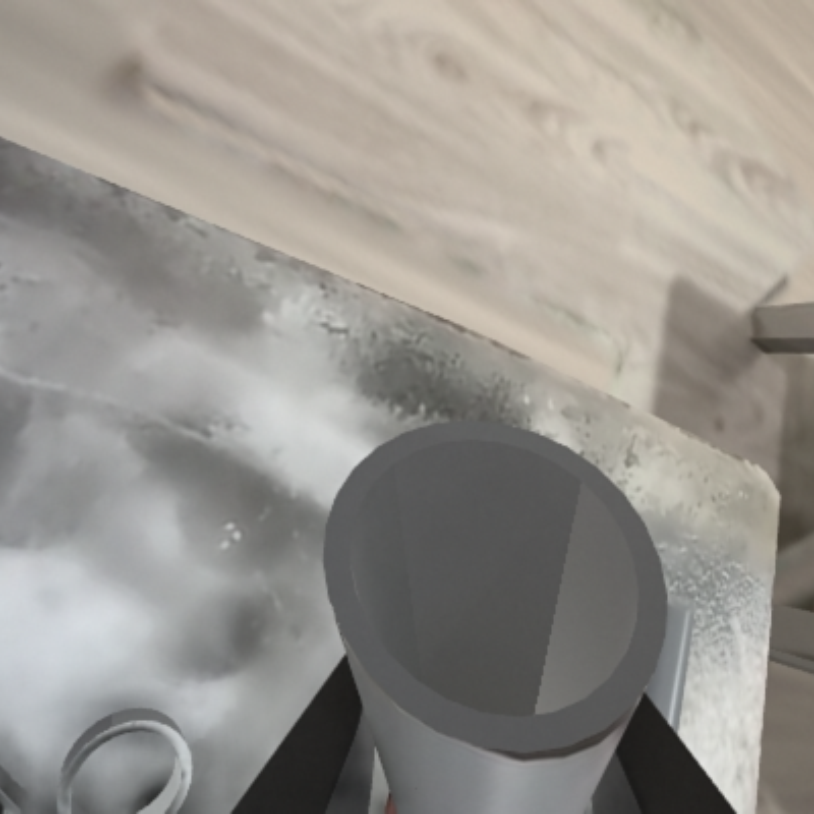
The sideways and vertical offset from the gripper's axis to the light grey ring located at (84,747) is 8.9 centimeters to the left and 5.7 centimeters down.
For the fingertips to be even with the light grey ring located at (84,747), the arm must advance 2.5 centimeters.
